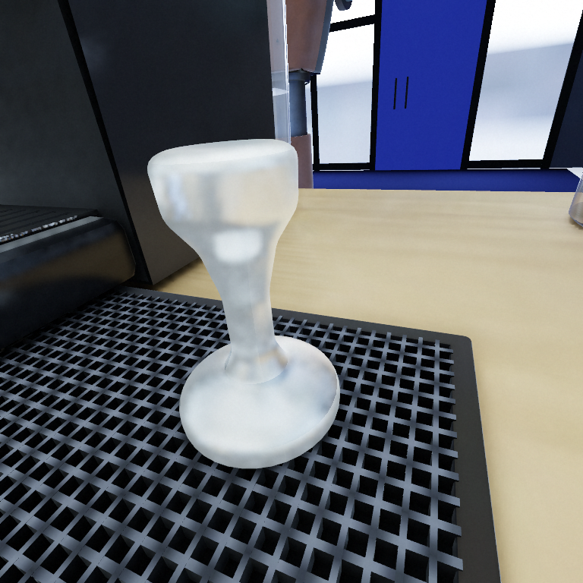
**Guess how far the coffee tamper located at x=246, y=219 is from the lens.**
6.4 cm

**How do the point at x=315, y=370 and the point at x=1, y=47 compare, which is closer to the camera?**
the point at x=315, y=370

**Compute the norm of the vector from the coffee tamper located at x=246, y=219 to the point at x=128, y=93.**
15.1 cm

